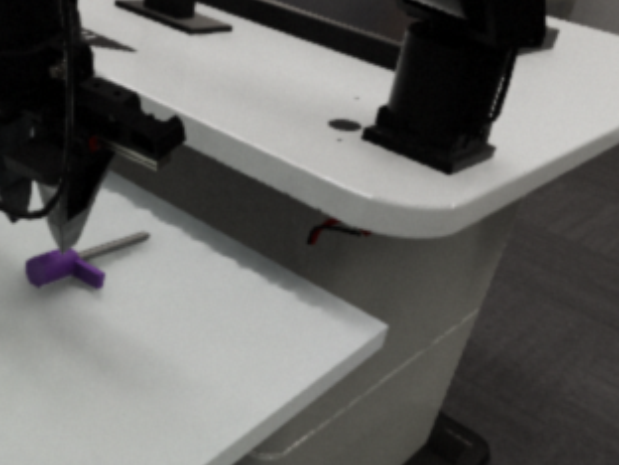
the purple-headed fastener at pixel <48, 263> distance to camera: 15.4 inches
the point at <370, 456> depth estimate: 41.0 inches
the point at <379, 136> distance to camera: 18.9 inches
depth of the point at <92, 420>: 12.5 inches
